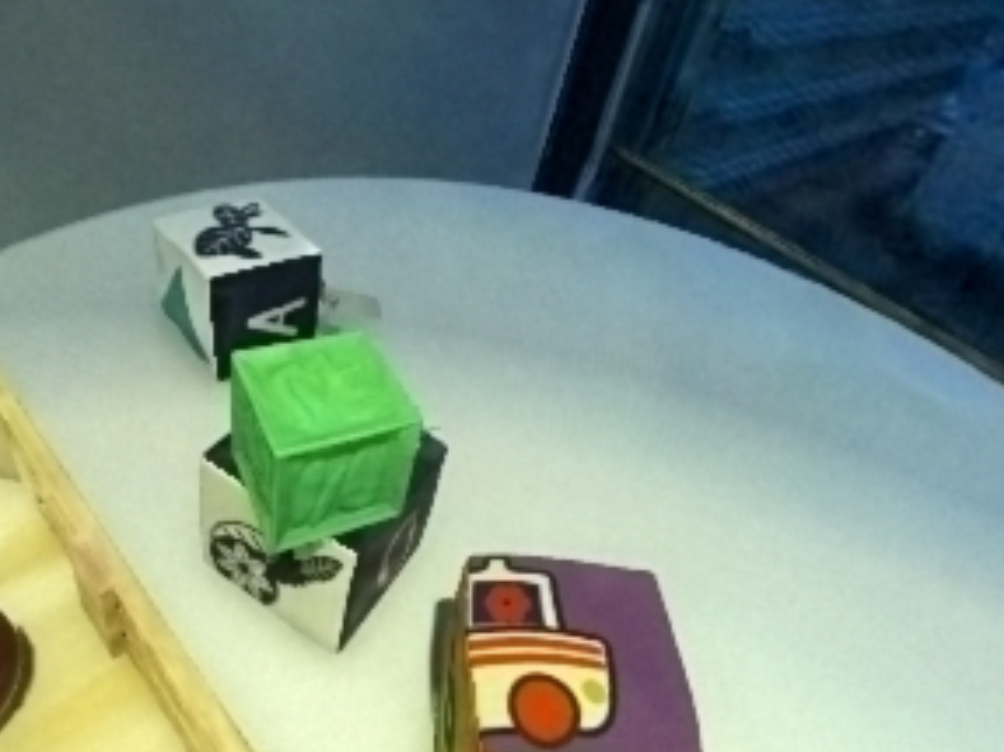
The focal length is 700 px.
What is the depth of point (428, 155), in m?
1.109
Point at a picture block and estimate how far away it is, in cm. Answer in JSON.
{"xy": [603, 694], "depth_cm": 22.5}
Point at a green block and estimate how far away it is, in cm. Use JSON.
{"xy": [323, 403], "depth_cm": 24.5}
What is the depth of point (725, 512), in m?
0.415
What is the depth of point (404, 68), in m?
0.989
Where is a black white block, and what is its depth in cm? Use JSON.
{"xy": [327, 582], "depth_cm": 27.7}
